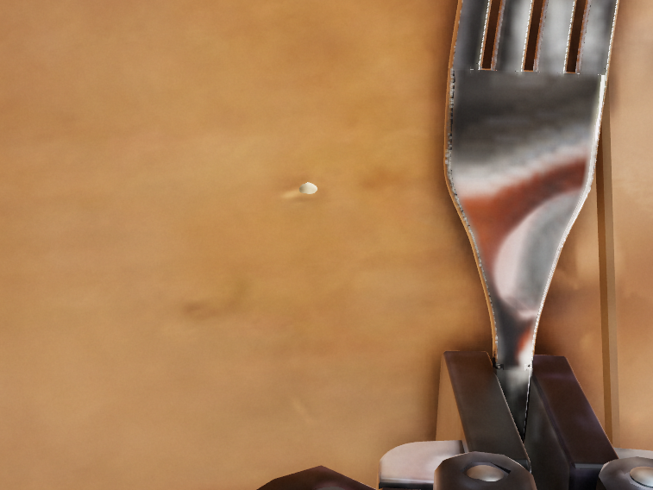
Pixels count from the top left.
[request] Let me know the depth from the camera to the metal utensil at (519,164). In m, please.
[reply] ~0.155 meters
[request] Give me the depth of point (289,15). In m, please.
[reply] ~0.152 meters
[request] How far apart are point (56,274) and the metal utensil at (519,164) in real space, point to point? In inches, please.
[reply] ~2.9 inches
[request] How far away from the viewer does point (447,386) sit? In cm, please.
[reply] ~15.7 centimeters
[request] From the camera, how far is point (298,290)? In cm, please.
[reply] ~16.3 centimeters
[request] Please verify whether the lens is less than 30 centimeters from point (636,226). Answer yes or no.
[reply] yes
